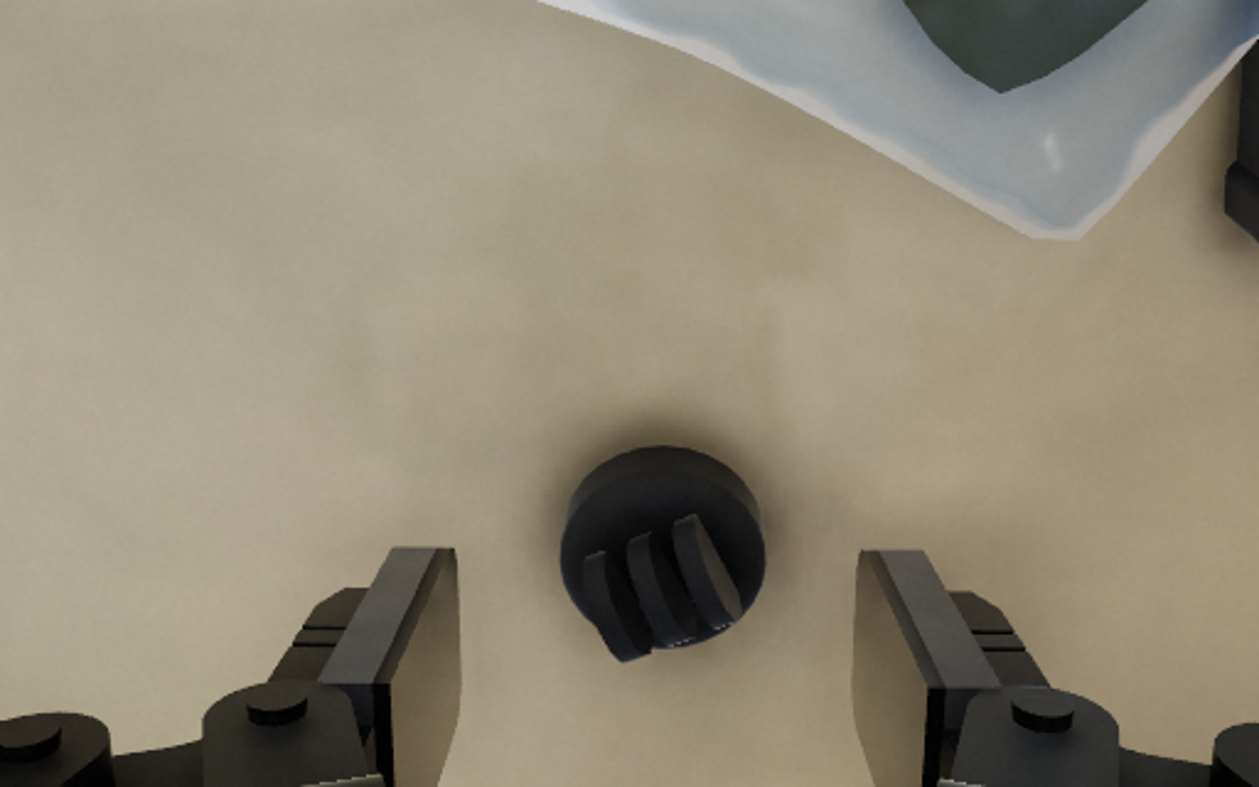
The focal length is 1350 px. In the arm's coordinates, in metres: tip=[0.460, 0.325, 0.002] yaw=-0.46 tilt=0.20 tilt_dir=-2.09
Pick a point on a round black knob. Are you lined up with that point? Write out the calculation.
Round black knob: at (657, 512)
Spot straight below the gripper: (656, 589)
Gap right in the image ≈ 0.000 m
Gap up in the image ≈ 0.005 m
Image right, in the arm's axes = (cos(yaw), sin(yaw)) = (cos(-0.46), sin(-0.46)) = (0.896, -0.444)
Image up, in the arm's axes = (-sin(yaw), cos(yaw)) = (0.444, 0.896)
Move = gap right × image right + gap up × image up = 0.000 × (0.896, -0.444) + 0.005 × (0.444, 0.896) = (0.002, 0.004) m
Target = tip + move = (0.460, 0.325) + (0.002, 0.004) = (0.462, 0.329) m
Length of the move = √(0.002² + 0.004²) = 0.004 m
Lined up (within 0.02 m)? 0.004 < 0.02, so yes
